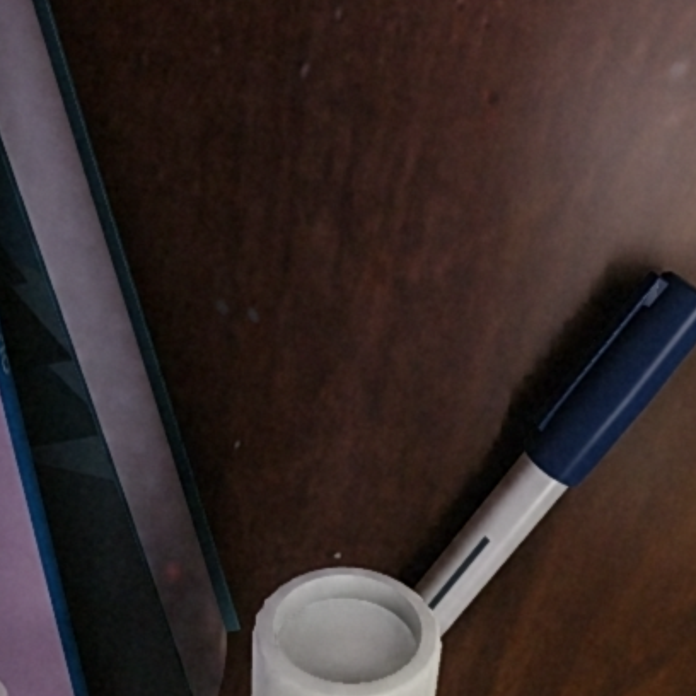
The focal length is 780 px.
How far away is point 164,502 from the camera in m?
0.136

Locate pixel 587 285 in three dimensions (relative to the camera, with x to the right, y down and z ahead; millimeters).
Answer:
(44, -11, 142)

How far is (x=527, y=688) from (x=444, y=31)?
0.142m

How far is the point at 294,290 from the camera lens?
0.469 ft

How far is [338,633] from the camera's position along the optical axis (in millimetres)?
83

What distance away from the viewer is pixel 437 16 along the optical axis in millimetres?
125

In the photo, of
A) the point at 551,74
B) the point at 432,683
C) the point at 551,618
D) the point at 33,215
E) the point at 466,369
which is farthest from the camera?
the point at 551,618

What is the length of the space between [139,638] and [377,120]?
0.311 ft

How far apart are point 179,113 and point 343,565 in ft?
0.316

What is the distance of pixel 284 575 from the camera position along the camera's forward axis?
167mm

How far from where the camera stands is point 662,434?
0.506ft

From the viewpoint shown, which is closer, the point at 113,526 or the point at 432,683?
the point at 432,683

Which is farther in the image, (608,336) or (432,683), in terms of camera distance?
(608,336)

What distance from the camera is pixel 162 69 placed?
128 millimetres

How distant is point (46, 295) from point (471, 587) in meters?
0.097

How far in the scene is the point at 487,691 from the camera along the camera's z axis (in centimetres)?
18.0

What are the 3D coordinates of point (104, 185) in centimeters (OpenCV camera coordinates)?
(-4.2, -2.8, 13.5)

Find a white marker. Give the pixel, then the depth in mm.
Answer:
[447, 584], 155 mm
